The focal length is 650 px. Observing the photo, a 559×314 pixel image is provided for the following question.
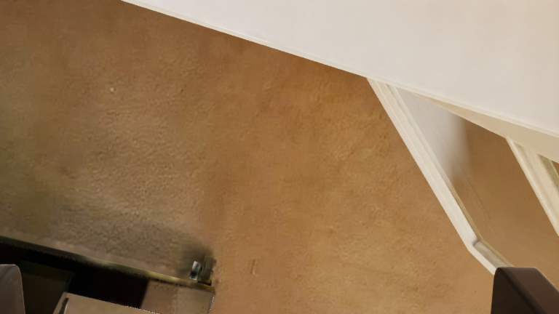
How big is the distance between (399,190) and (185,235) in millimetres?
468

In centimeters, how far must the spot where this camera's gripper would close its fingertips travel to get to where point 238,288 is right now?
130.9

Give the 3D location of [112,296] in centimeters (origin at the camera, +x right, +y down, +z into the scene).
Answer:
(-32.5, 27.3, 126.7)

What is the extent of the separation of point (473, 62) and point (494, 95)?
0.048 feet

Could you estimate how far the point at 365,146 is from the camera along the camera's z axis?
137.0cm

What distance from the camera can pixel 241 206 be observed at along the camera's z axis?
1.37 metres

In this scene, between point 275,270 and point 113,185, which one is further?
point 275,270

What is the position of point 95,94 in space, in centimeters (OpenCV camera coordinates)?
(-36.0, -12.3, 127.6)

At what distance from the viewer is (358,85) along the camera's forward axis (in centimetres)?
133.6

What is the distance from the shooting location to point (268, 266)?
4.621 feet

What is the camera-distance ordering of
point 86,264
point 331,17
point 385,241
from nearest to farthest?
point 331,17, point 86,264, point 385,241

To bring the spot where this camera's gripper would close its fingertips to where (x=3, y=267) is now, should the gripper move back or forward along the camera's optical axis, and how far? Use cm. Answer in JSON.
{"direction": "back", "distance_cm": 1.9}

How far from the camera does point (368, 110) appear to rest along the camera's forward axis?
1351mm

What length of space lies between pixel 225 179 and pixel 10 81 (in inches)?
18.08

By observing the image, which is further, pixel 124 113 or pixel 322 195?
pixel 322 195

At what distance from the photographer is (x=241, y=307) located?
1424mm

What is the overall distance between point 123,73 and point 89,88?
0.238 ft

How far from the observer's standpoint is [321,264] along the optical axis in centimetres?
142.2

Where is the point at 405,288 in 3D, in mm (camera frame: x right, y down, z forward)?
(284, 297, 1462)

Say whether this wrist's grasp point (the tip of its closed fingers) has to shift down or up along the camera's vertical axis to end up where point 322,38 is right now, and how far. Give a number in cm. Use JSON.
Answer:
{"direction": "up", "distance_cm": 6.6}

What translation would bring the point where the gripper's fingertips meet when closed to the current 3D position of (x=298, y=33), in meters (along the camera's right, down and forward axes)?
(0.010, -0.067, 0.084)

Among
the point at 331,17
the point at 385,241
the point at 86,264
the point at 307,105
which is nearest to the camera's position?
the point at 331,17

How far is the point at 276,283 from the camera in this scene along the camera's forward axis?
4.662 feet

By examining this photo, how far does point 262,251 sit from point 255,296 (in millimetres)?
106

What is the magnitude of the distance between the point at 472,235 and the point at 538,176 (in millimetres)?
636

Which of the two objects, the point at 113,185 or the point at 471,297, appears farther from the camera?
the point at 471,297

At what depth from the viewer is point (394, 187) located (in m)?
1.40
